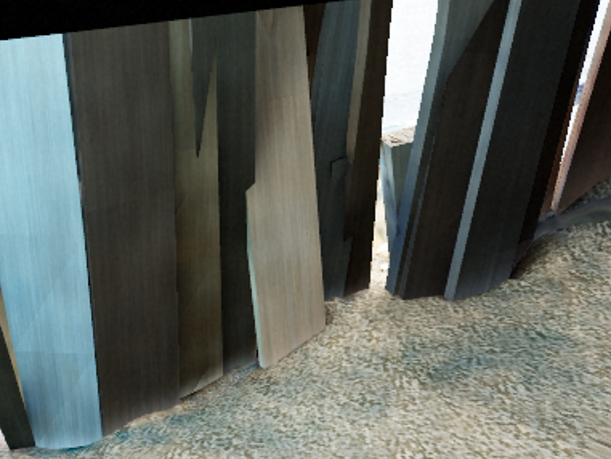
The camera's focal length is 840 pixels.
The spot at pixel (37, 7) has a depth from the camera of 70 centimeters.
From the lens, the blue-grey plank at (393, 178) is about 209 centimeters away.
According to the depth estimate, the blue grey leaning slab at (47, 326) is 184 centimeters from the camera.
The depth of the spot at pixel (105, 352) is 188 centimeters.
